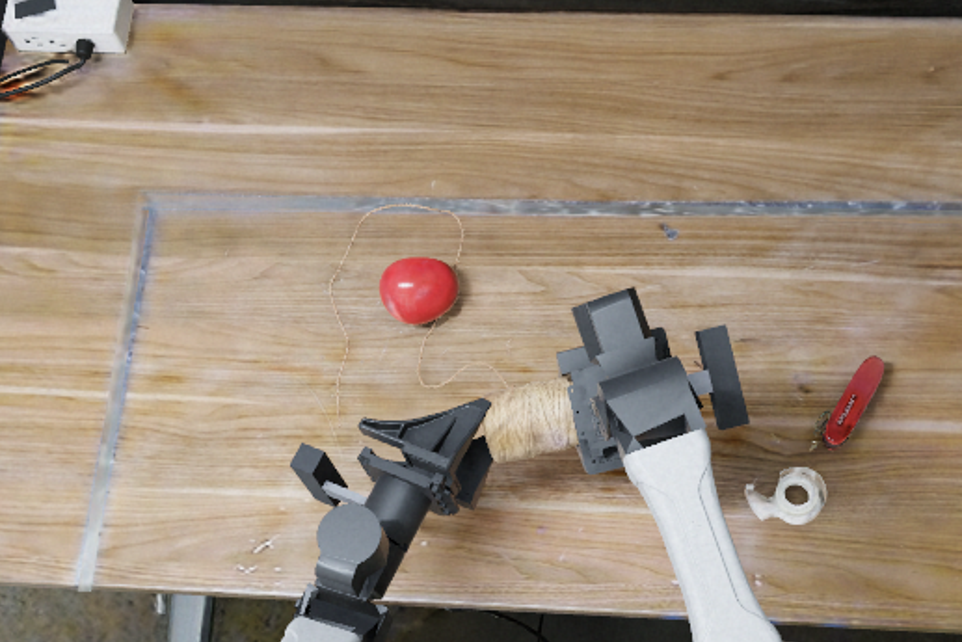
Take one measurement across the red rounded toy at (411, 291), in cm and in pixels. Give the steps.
Real size ~ 8.8 cm
Edge pixels: (379, 291), (459, 291)
Apparent size = 459 - 379 = 80 px
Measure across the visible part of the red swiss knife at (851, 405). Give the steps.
Real size ~ 10.8 cm
Edge pixels: (822, 442), (883, 365)
Apparent size = sqrt((883 - 822)**2 + (442 - 365)**2) = 98 px
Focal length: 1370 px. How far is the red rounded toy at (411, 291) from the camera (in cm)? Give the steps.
Depth = focal length * real size / apparent size = 1370 * 8.8 / 80 = 150.7 cm
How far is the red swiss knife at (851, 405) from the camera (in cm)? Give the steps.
Depth = focal length * real size / apparent size = 1370 * 10.8 / 98 = 151.0 cm
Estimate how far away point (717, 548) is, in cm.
103.9
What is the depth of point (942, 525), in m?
1.456
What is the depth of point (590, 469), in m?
1.255
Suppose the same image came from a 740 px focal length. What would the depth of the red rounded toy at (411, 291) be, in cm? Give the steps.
Depth = focal length * real size / apparent size = 740 * 8.8 / 80 = 81.4 cm
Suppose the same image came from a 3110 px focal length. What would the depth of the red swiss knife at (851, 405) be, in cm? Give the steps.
Depth = focal length * real size / apparent size = 3110 * 10.8 / 98 = 342.7 cm
